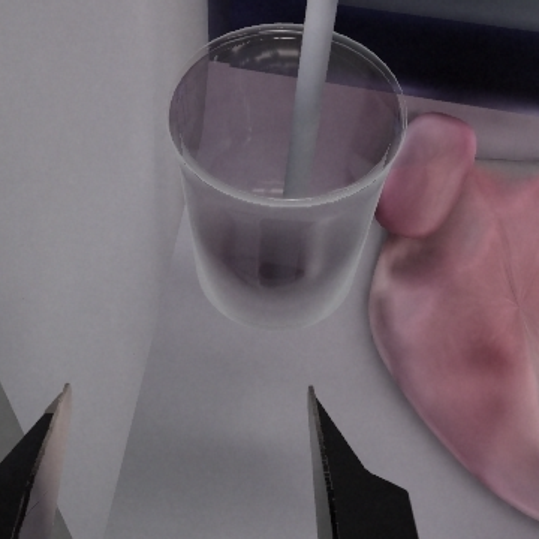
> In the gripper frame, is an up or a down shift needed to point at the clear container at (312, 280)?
Down.
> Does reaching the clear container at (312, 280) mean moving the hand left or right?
Right.
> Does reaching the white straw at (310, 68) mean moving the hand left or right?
Right.
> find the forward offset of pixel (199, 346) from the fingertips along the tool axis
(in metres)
0.232 m.
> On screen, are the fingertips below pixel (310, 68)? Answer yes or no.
Yes.
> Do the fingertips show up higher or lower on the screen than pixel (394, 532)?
Higher.
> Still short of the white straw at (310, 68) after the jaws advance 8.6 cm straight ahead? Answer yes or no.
Yes.
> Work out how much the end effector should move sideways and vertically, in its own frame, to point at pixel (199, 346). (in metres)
Left 0.008 m; down 0.155 m.
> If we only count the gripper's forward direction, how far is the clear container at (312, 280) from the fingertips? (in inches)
8.4 in.
